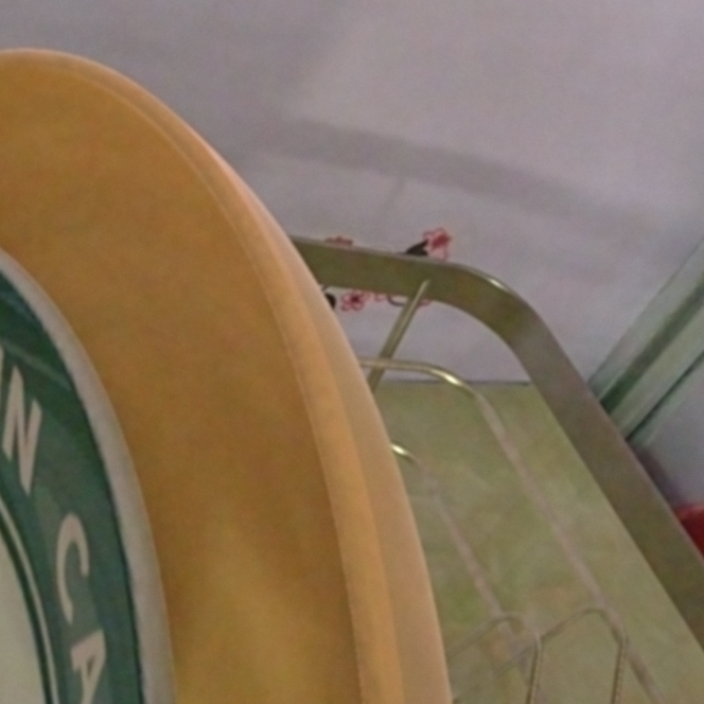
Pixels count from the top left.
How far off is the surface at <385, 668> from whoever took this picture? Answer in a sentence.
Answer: The estimated depth of the surface at <385, 668> from the camera is 8.3 cm.
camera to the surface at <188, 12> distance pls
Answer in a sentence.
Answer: Along the camera's viewing axis, the surface at <188, 12> is 30.9 cm out.
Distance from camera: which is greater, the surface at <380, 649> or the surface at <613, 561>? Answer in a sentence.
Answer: Seen from the camera, of the surface at <380, 649> and the surface at <613, 561> the further one is the surface at <613, 561>.
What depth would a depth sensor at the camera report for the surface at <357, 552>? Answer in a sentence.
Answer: The camera is separated from the surface at <357, 552> by 8.6 cm.
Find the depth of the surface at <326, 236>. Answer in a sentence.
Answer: As far as I can tell, the surface at <326, 236> is 39.7 cm from the camera.
